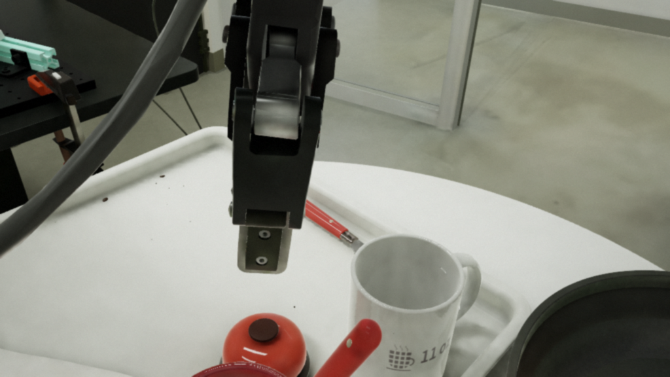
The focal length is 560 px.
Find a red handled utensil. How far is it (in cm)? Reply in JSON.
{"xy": [352, 355], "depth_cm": 28.3}
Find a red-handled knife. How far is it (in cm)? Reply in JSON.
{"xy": [339, 231], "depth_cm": 56.5}
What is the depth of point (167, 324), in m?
0.474
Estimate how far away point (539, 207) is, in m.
1.847
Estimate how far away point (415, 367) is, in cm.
40.0
